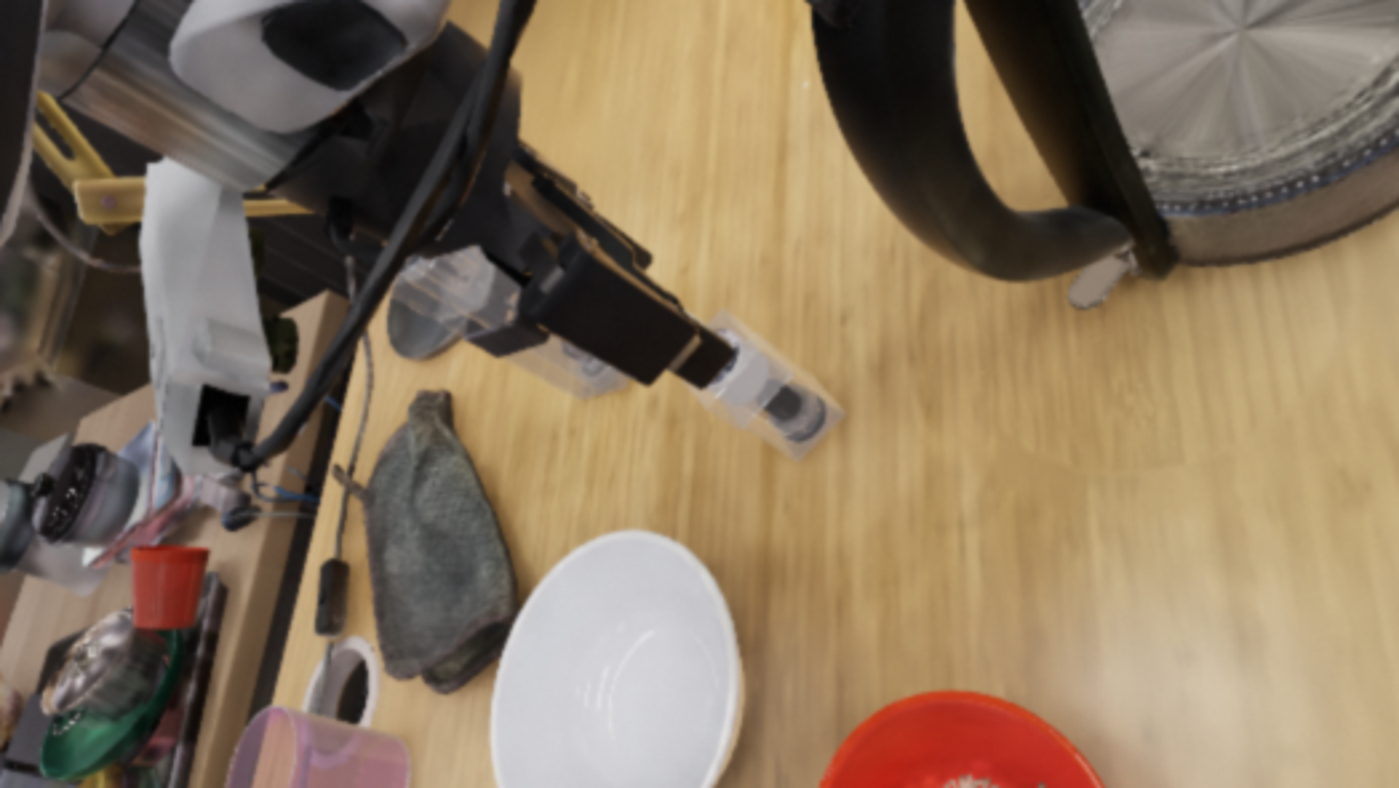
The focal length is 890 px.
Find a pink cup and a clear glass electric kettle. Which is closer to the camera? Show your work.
Pink cup: pixel (372, 778), depth ≈ 53.6 cm
Clear glass electric kettle: pixel (1197, 81), depth ≈ 27.1 cm
Depths: 27.1 < 53.6
Answer: clear glass electric kettle
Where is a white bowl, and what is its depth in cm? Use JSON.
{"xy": [658, 695], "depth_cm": 45.4}
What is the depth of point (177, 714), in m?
0.931
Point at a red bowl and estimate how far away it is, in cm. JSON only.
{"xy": [935, 743], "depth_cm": 33.8}
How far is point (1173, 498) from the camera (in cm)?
33.8
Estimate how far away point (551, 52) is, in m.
0.768
